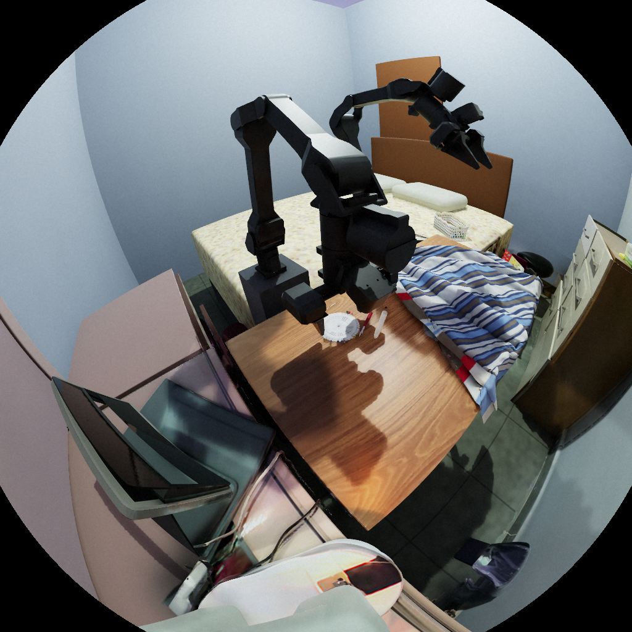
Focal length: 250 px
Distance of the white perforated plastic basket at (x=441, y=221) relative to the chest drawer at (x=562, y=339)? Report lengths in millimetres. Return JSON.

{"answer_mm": 844}

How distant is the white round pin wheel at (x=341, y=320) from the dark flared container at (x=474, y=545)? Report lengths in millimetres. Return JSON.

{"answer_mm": 1047}

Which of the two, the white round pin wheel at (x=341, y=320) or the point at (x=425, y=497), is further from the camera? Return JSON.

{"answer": "point at (x=425, y=497)"}

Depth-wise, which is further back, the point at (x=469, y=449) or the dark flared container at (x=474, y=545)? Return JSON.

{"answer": "point at (x=469, y=449)"}

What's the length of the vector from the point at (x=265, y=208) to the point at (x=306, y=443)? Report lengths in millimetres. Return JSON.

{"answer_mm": 446}

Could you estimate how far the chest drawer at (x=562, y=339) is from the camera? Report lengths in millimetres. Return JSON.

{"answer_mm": 677}

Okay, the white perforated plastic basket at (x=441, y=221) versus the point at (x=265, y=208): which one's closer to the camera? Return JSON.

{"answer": "point at (x=265, y=208)"}

